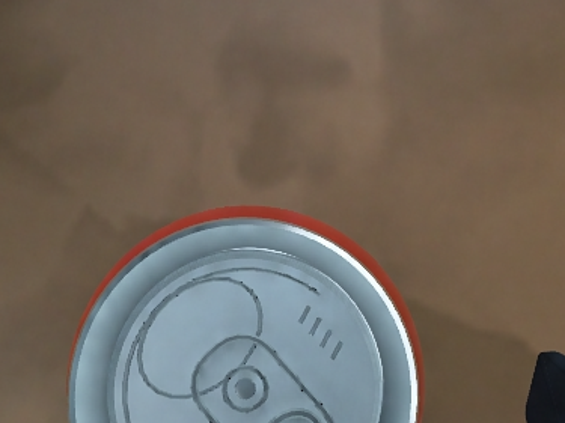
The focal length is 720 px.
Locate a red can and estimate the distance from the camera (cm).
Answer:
(262,316), 11.8 cm

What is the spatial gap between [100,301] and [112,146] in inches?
5.37

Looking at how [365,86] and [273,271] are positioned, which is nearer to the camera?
[273,271]

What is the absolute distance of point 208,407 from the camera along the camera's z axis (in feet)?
0.38

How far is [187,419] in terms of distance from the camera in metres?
0.12

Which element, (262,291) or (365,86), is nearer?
(262,291)

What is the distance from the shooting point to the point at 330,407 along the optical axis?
0.381 feet

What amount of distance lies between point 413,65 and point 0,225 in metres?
0.15

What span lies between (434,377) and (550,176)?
79 mm

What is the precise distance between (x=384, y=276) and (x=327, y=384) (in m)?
0.03

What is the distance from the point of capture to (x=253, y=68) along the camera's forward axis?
24.7 cm

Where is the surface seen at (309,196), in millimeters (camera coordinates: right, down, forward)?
(9, -5, 241)

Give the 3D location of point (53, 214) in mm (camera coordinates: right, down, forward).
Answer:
(-75, 1, 238)

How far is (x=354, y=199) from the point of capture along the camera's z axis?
0.24 m

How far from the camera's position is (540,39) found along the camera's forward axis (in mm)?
251

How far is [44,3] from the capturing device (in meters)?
0.25

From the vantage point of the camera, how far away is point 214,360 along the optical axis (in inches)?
4.59
